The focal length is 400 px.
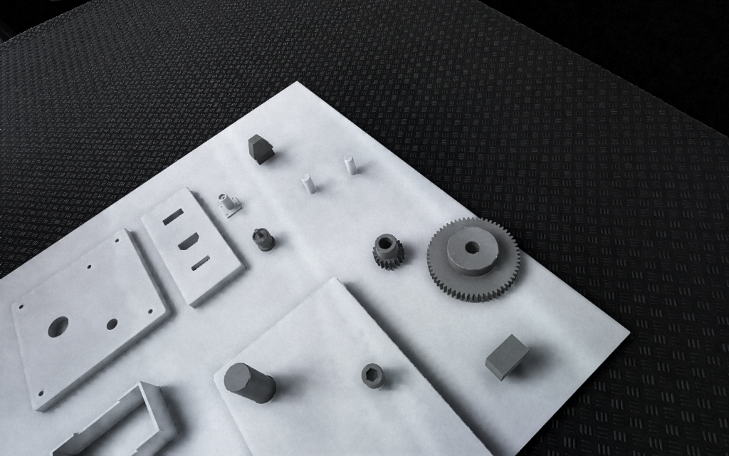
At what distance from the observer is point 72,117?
0.504 meters

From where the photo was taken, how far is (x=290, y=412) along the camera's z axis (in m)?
0.241

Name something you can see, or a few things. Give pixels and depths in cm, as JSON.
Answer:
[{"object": "small grey gear", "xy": [385, 254], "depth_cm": 28.1}, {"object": "small grey block", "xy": [499, 365], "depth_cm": 22.0}, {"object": "grey peg", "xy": [251, 378], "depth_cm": 22.2}, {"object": "large grey gear", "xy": [475, 263], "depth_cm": 26.0}]

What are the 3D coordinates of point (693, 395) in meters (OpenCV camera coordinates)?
(0.184, 0.094, 0.222)

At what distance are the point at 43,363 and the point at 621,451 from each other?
15.49 inches

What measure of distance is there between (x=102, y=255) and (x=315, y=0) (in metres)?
0.416

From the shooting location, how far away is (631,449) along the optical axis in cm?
21.5

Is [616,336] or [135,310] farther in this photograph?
[135,310]

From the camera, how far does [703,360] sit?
0.753 ft

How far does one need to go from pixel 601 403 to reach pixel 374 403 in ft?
0.428

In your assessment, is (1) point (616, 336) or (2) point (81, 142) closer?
(1) point (616, 336)

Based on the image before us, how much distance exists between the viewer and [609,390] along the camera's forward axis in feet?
0.759

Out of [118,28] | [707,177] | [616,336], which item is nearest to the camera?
[616,336]

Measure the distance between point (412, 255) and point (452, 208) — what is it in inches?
2.00

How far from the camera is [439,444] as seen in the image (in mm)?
216

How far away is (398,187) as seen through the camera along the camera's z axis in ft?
1.091

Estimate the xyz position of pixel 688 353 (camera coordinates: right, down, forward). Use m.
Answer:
(0.190, 0.073, 0.233)

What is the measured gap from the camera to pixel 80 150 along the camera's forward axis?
46.4cm
